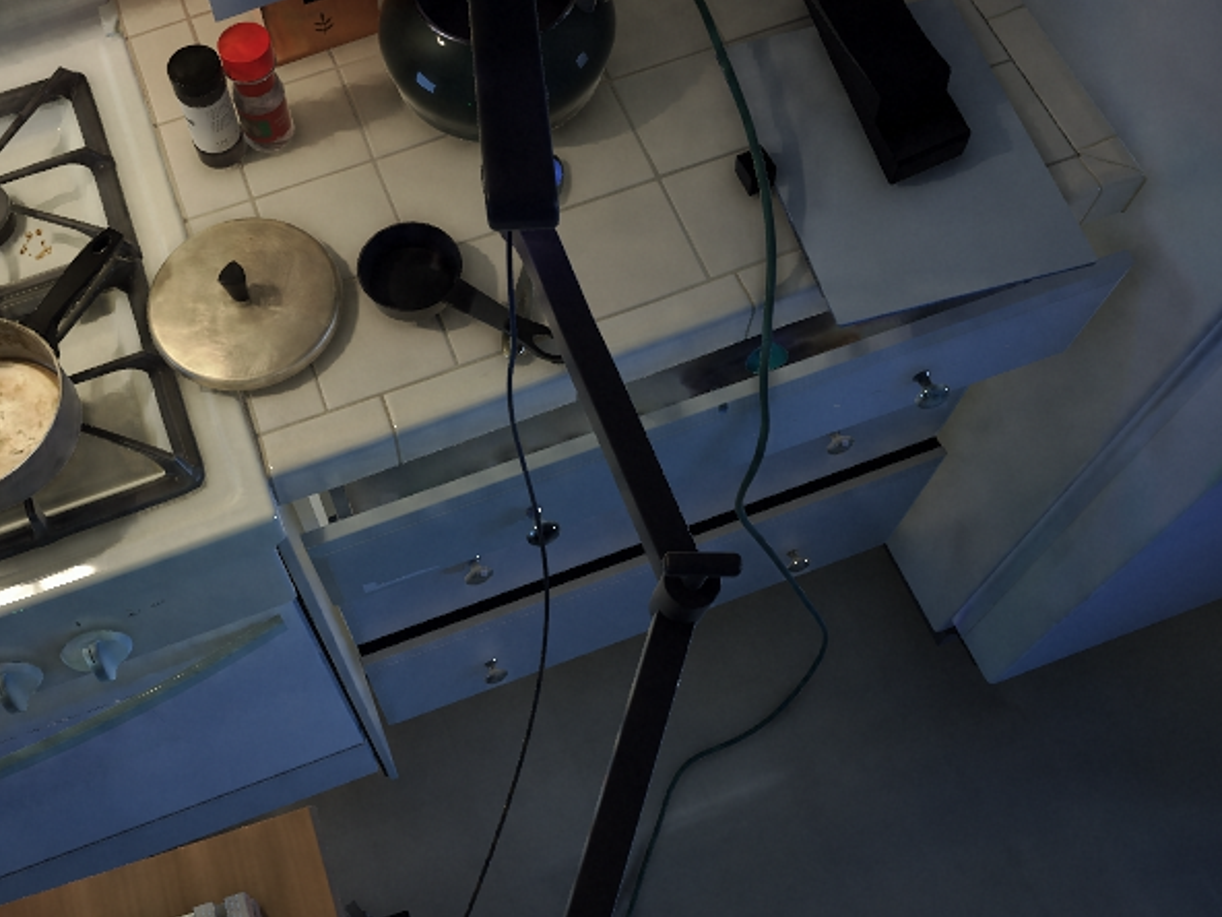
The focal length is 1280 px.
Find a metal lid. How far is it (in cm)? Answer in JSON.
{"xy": [219, 337], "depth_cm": 103.1}
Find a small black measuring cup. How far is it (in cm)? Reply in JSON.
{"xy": [413, 267], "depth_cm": 106.8}
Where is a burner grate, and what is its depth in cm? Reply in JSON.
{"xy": [190, 471], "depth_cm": 99.8}
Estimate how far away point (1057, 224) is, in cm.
103.2
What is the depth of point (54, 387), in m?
1.02
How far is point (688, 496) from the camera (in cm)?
141.8
